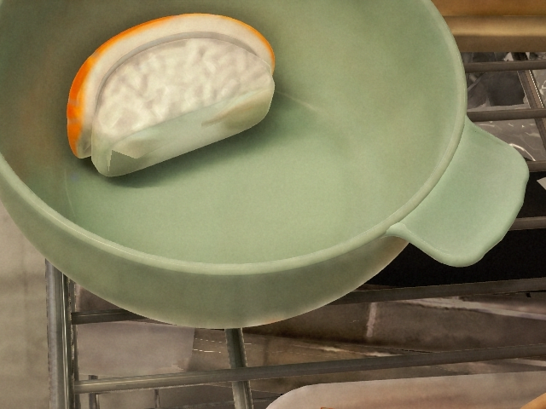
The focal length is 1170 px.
Input: Let me know whether pixel 84,130 is farther from the camera than 20 cm. Return a boolean.
Output: True
Input: Compute the depth of the sushi toy seen at 159,69 in camera coordinates. Reply in plain English.
Output: Roughly 30.8 cm.
Input: which one is more distant pixel 444,12 or pixel 433,354
Reply in plain English.
Output: The farther one is pixel 444,12.
Input: What depth does the camera see pixel 478,346 at? Reply in plain English.
Output: Estimated at 94.1 cm.
Input: Please compute the straight-line distance between pixel 478,346 and the sushi toy seen at 159,69. Reply in plain English.
Output: Somewhere around 68.0 cm.
Input: Judging by depth only, is pixel 152,369 nearer to the viewer than pixel 525,397? Return a boolean.
Output: False
Input: What is the distance between the camera and pixel 496,239? Reply in plain English.
Output: I'd estimate 25.9 cm.
